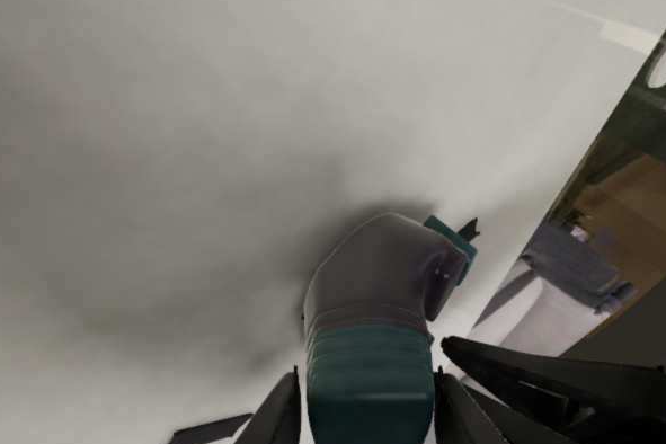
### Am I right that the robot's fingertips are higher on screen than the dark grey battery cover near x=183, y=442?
Yes.

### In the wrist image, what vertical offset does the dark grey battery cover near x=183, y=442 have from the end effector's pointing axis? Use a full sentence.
In the wrist camera image, the vertical offset of the dark grey battery cover near x=183, y=442 from the gripper's pointing line is 90 mm down.

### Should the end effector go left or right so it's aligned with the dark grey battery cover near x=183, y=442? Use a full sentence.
Relative to the gripper, the dark grey battery cover near x=183, y=442 is on the left.

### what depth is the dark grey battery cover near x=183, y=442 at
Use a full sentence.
Looking through the camera, the dark grey battery cover near x=183, y=442 is about 175 mm away.

